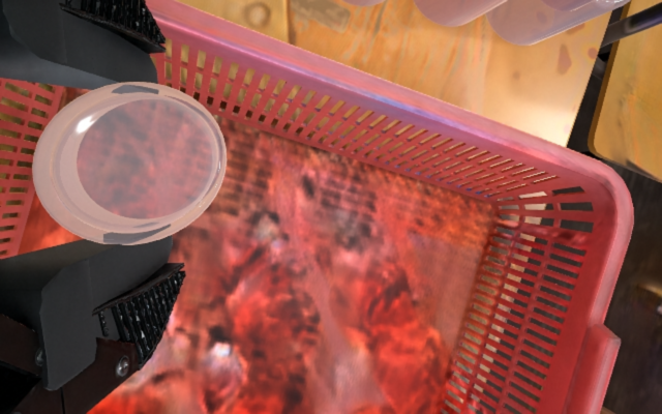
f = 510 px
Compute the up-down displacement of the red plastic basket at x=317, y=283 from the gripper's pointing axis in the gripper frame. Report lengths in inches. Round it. 4in down
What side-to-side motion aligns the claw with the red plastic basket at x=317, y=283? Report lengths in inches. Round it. 1in right
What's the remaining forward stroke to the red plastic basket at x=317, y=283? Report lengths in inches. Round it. 7in
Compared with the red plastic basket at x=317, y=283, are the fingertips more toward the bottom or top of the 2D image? top
